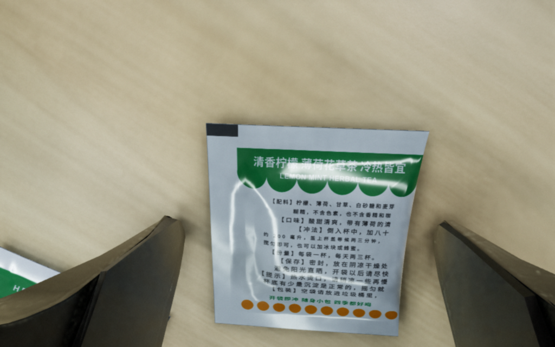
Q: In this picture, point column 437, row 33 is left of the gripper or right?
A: Going by the photo, right.
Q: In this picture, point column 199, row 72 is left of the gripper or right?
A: Going by the photo, left.
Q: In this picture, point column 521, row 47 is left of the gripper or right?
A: Going by the photo, right.
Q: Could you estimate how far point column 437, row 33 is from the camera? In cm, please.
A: The camera is 12.8 cm from point column 437, row 33.
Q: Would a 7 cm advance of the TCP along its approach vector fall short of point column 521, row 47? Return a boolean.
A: false
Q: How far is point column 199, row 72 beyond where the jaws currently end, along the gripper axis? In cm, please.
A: Point column 199, row 72: 2.9 cm.
